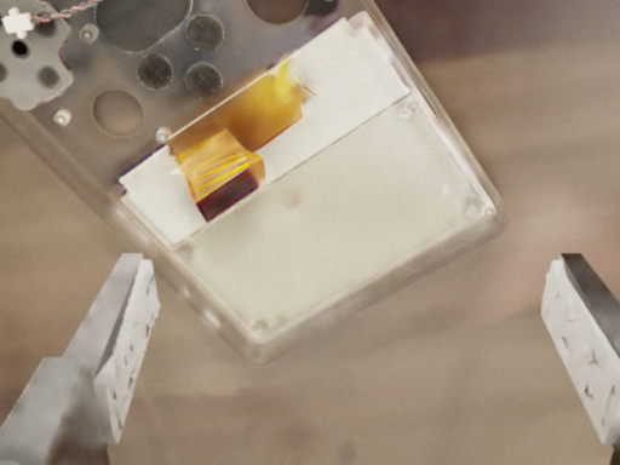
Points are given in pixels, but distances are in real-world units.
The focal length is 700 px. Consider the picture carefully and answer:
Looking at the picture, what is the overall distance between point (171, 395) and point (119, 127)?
9.2 centimetres

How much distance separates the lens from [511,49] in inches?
6.54

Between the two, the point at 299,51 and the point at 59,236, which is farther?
the point at 59,236

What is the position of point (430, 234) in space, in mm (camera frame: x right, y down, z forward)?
(32, 0, 187)

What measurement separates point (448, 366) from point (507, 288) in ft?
0.108

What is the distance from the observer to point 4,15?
0.496 ft

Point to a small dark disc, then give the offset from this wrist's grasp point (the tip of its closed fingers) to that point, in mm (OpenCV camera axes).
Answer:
[207,84], offset (-33, -47, 11)

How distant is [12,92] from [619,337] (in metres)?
0.138

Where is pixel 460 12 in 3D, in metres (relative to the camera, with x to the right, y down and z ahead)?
(0.035, -0.051, 0.162)

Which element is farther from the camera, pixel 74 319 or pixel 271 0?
pixel 74 319

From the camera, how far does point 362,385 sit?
0.222m

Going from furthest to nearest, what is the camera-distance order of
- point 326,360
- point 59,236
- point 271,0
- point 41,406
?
point 326,360 → point 59,236 → point 271,0 → point 41,406

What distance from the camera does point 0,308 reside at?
205 mm

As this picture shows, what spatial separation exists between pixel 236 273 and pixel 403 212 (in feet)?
0.161

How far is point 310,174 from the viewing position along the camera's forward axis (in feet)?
0.584

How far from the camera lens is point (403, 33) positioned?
164 millimetres

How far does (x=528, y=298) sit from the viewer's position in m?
0.204

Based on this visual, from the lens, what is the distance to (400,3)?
16.0cm
